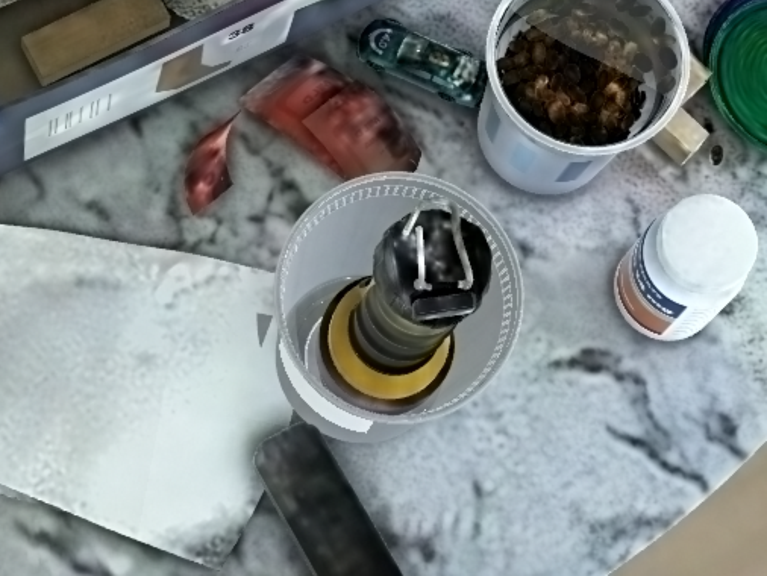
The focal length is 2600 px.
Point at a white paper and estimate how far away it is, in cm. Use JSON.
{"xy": [105, 338], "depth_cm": 131.3}
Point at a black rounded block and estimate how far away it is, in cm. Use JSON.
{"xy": [341, 519], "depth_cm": 127.3}
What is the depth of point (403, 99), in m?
1.372
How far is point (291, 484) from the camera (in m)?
1.278
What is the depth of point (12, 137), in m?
1.287
